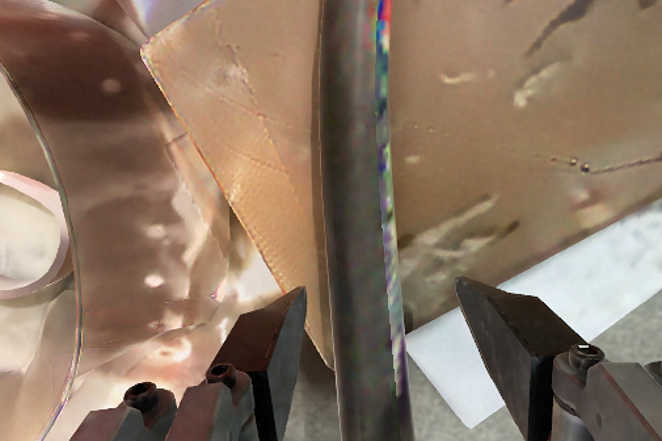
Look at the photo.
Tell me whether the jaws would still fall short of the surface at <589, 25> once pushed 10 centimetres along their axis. No.
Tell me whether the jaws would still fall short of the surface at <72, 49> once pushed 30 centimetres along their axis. No.
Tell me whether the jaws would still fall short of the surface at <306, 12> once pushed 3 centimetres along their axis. Yes.
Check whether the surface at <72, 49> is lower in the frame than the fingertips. No.
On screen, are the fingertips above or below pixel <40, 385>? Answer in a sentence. In the picture, the fingertips are above pixel <40, 385>.
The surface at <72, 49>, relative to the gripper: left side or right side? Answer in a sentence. To bring the tool in line with the surface at <72, 49>, nudge it left.
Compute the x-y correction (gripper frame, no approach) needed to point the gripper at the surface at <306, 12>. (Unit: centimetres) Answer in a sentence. In gripper coordinates, pointing the fingers straight at the surface at <306, 12> calls for a shift of 2.9 centimetres left and 9.9 centimetres up.
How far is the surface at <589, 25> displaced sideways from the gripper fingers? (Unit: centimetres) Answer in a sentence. Relative to the jaws, the side-to-side position of the surface at <589, 25> is 8.5 centimetres right.
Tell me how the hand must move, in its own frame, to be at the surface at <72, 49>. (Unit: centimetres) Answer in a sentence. The hand-frame displacement from the fingertips to the surface at <72, 49> is 16.9 centimetres left, 9.6 centimetres up and 11.4 centimetres forward.
